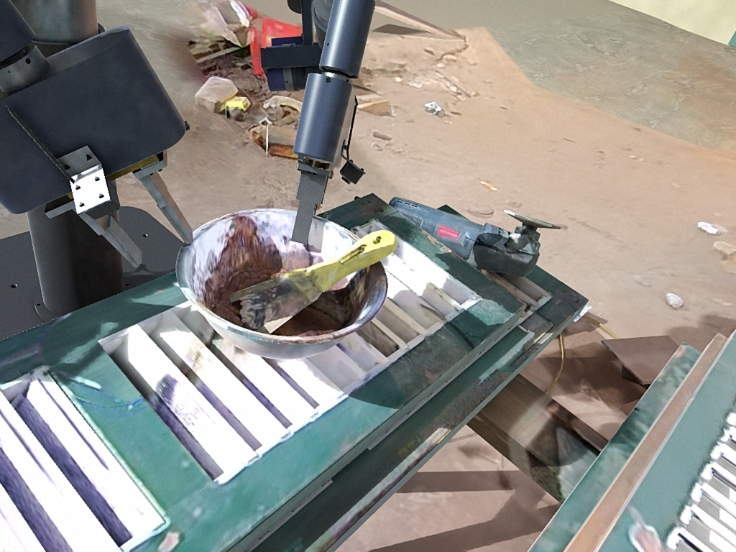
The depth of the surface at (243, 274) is 65.2 cm.
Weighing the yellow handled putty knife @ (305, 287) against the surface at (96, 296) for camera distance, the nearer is the yellow handled putty knife @ (305, 287).
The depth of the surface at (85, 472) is 52.6 cm.
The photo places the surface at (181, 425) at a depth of 59.2 cm.
